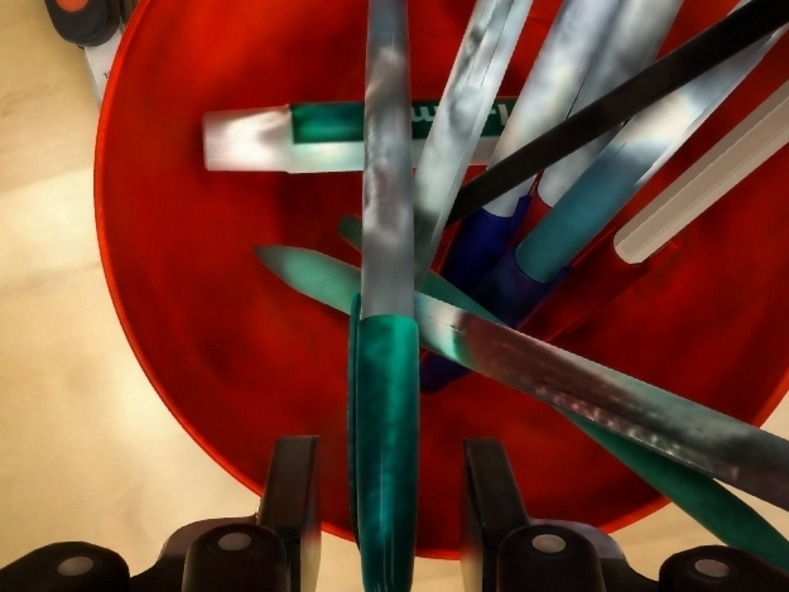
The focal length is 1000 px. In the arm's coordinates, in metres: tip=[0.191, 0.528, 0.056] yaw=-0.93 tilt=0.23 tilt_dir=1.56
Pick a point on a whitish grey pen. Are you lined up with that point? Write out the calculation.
Whitish grey pen: pixel (460, 96)
Where the gripper would land: (397, 471)
Offset right in the picture: about 0.009 m
Offset up in the picture: about 0.068 m
Picture right, in the arm's axes = (cos(yaw), sin(yaw)) = (cos(-0.93), sin(-0.93)) = (0.598, -0.802)
Picture up, in the arm's axes = (-sin(yaw), cos(yaw)) = (0.802, 0.598)
Move = offset right * picture right + offset up * picture up = 0.009 * (0.598, -0.802) + 0.068 * (0.802, 0.598) = (0.060, 0.033) m
Target = tip + move = (0.191, 0.528) + (0.060, 0.033) = (0.251, 0.561) m
Distance to move = sqrt(0.060^2 + 0.033^2) = 0.068 m
Lined up (within 0.02 m)? 0.068 >= 0.02, so no
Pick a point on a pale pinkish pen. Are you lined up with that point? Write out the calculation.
Pale pinkish pen: pixel (700, 183)
Where the gripper would land: (397, 471)
Offset right in the picture: about 0.054 m
Offset up in the picture: about 0.052 m
Picture right, in the arm's axes = (cos(yaw), sin(yaw)) = (cos(-0.93), sin(-0.93)) = (0.598, -0.802)
Picture up, in the arm's axes = (-sin(yaw), cos(yaw)) = (0.802, 0.598)
Move = offset right * picture right + offset up * picture up = 0.054 * (0.598, -0.802) + 0.052 * (0.802, 0.598) = (0.074, -0.012) m
Target = tip + move = (0.191, 0.528) + (0.074, -0.012) = (0.265, 0.516) m
Distance to move = sqrt(0.074^2 + (-0.012)^2) = 0.075 m
Lined up (within 0.02 m)? 0.075 >= 0.02, so no
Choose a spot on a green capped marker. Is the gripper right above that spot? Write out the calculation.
Green capped marker: pixel (385, 23)
Where the gripper would land: (397, 471)
Offset right in the picture: about -0.010 m
Offset up in the picture: about 0.087 m
Picture right, in the arm's axes = (cos(yaw), sin(yaw)) = (cos(-0.93), sin(-0.93)) = (0.598, -0.802)
Picture up, in the arm's axes = (-sin(yaw), cos(yaw)) = (0.802, 0.598)
Move = offset right * picture right + offset up * picture up = -0.010 * (0.598, -0.802) + 0.087 * (0.802, 0.598) = (0.064, 0.060) m
Target = tip + move = (0.191, 0.528) + (0.064, 0.060) = (0.255, 0.588) m
Distance to move = sqrt(0.064^2 + 0.060^2) = 0.088 m
Lined up (within 0.02 m)? 0.088 >= 0.02, so no
